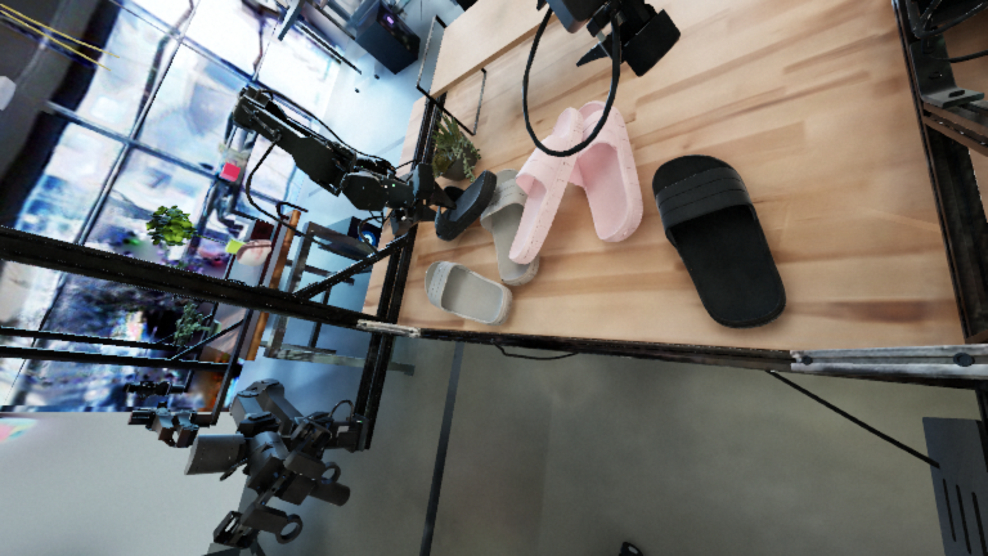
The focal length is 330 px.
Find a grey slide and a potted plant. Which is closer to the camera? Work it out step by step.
Grey slide: pixel (467, 300), depth ≈ 65.3 cm
Potted plant: pixel (447, 158), depth ≈ 76.5 cm
Compare the depths: 65.3 < 76.5
Closer to the camera: grey slide
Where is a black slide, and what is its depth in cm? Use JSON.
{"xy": [444, 227], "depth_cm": 70.2}
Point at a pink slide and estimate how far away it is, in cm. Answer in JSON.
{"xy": [548, 173], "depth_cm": 49.5}
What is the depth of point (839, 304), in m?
0.333
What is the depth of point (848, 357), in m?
0.288
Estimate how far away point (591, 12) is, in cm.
27.3
